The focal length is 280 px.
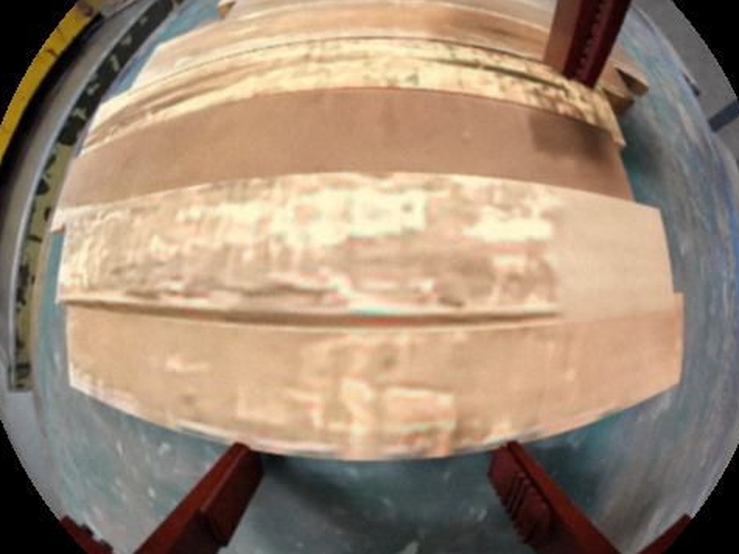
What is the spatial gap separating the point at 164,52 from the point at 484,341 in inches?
10.56

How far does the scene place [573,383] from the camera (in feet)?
0.278

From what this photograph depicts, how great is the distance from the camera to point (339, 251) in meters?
0.092

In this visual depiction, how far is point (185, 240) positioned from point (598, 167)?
0.632ft

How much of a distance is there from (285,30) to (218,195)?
0.365 feet

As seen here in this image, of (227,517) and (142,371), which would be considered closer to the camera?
(227,517)

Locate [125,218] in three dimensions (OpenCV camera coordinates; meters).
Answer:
(-0.119, -0.028, 0.096)

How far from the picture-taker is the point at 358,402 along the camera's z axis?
0.086 meters

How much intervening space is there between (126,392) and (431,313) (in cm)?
13.9

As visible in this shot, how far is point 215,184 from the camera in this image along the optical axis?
97 mm

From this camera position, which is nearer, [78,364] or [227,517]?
[227,517]

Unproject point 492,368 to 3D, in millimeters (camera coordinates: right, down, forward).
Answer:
(43, 32, 87)

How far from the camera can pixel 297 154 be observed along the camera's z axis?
0.324 feet

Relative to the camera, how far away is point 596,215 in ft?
0.306

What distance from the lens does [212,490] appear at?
56mm

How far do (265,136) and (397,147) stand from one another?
0.182 ft

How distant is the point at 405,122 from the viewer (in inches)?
3.96

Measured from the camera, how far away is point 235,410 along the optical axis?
0.086m

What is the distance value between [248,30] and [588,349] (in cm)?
24.9

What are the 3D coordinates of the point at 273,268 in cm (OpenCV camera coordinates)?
(-3.3, -0.3, 9.1)
